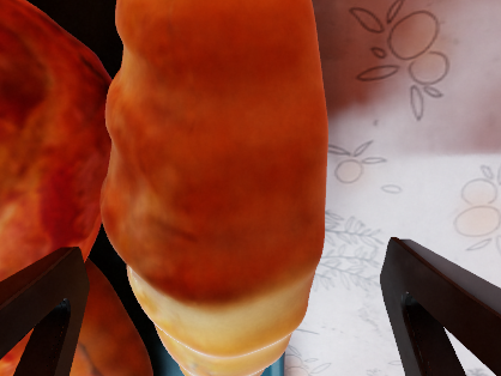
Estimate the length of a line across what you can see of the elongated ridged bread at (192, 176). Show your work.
Actual size ≈ 4.9 cm
Edge pixels: (108, 173), (327, 181)
Apparent size = √((327 − 108)² + (181 − 173)²) = 219 px
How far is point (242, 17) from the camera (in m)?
0.066
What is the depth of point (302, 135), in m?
0.073
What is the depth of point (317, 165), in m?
0.077
